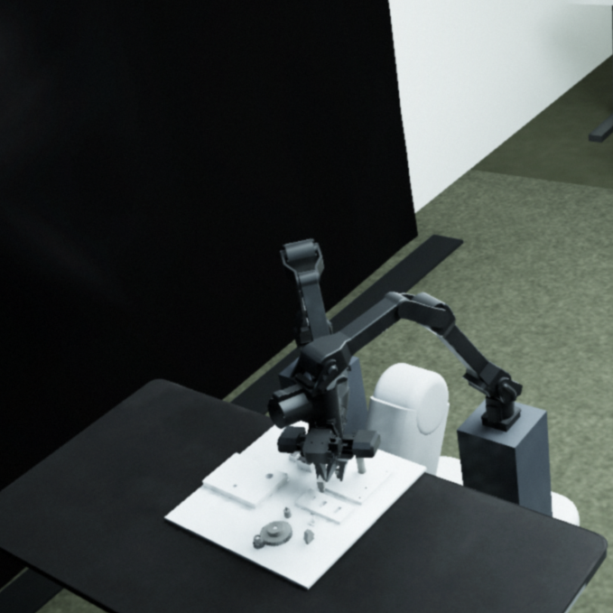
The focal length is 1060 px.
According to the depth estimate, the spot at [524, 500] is 7.4 feet from the camera.
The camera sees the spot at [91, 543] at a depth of 7.0 feet.
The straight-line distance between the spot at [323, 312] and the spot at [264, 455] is 1.1 feet.
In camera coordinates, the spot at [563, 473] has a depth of 10.6 feet.
